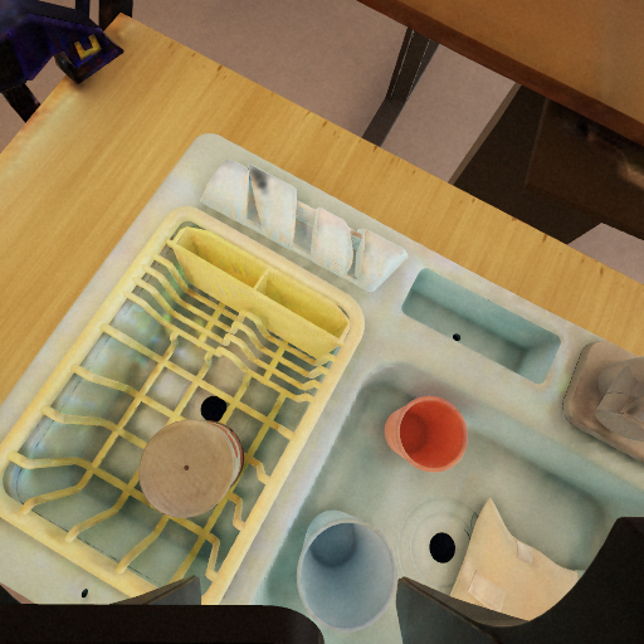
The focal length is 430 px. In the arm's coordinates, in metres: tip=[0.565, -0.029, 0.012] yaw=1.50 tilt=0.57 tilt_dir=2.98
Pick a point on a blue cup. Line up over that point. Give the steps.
Blue cup: at (354, 555)
Spot straight below the gripper: (292, 523)
Offset right in the picture ≈ 0.040 m
Offset up in the picture ≈ -0.027 m
Picture right, in the arm's axes = (cos(yaw), sin(yaw)) = (cos(1.50), sin(1.50)) = (0.071, 0.997)
Picture up, in the arm's axes = (-sin(yaw), cos(yaw)) = (-0.997, 0.071)
Move = offset right · picture right + offset up · picture up = 0.040 · (0.071, 0.997) + (-0.027) · (-0.997, 0.071) = (0.030, 0.038) m
New position = tip + move = (0.565, -0.029) + (0.030, 0.038) = (0.595, 0.009) m
Length of the move = √(0.030² + 0.038²) = 0.048 m
Lined up before the move (within 0.02 m)? 0.048 ≥ 0.02, so no
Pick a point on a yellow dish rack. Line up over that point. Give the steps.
Yellow dish rack: at (264, 302)
Spot straight below the gripper: (292, 523)
Offset right in the picture ≈ -0.020 m
Offset up in the picture ≈ 0.119 m
Picture right, in the arm's axes = (cos(yaw), sin(yaw)) = (cos(1.50), sin(1.50)) = (0.071, 0.997)
Picture up, in the arm's axes = (-sin(yaw), cos(yaw)) = (-0.997, 0.071)
Move = offset right · picture right + offset up · picture up = -0.020 · (0.071, 0.997) + 0.119 · (-0.997, 0.071) = (-0.120, -0.011) m
New position = tip + move = (0.565, -0.029) + (-0.120, -0.011) = (0.445, -0.040) m
Length of the move = √((-0.120)² + (-0.011)²) = 0.121 m
Lined up before the move (within 0.02 m)? 0.121 ≥ 0.02, so no
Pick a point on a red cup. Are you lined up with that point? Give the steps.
Red cup: at (433, 419)
Spot straight below the gripper: (292, 523)
Offset right in the picture ≈ 0.090 m
Offset up in the picture ≈ 0.058 m
Picture right, in the arm's axes = (cos(yaw), sin(yaw)) = (cos(1.50), sin(1.50)) = (0.071, 0.997)
Picture up, in the arm's axes = (-sin(yaw), cos(yaw)) = (-0.997, 0.071)
Move = offset right · picture right + offset up · picture up = 0.090 · (0.071, 0.997) + 0.058 · (-0.997, 0.071) = (-0.051, 0.094) m
New position = tip + move = (0.565, -0.029) + (-0.051, 0.094) = (0.514, 0.065) m
Length of the move = √((-0.051)² + 0.094²) = 0.107 m
Lined up (within 0.02 m)? 0.107 ≥ 0.02, so no
